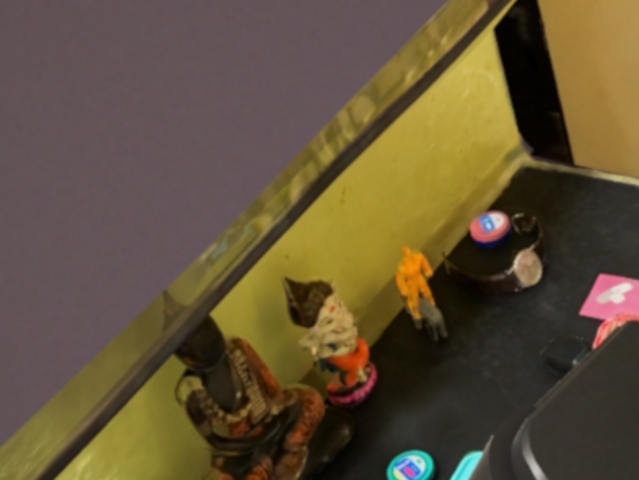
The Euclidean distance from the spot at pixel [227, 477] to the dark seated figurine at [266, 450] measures 0.046 meters.
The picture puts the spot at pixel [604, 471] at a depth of 0.624 meters.
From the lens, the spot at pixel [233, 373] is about 1.126 meters away.
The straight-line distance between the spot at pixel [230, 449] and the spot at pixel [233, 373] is 0.069 meters.
